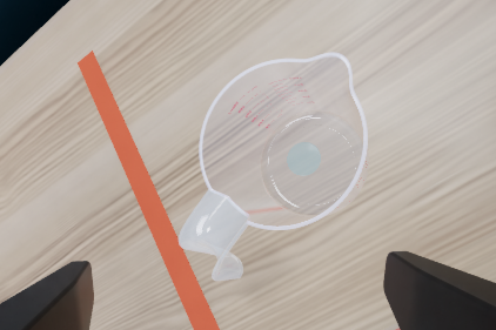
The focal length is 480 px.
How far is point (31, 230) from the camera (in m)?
0.45
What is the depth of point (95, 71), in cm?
43.2
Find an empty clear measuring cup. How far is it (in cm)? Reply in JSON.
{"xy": [281, 132], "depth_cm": 34.0}
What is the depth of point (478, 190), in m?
0.28
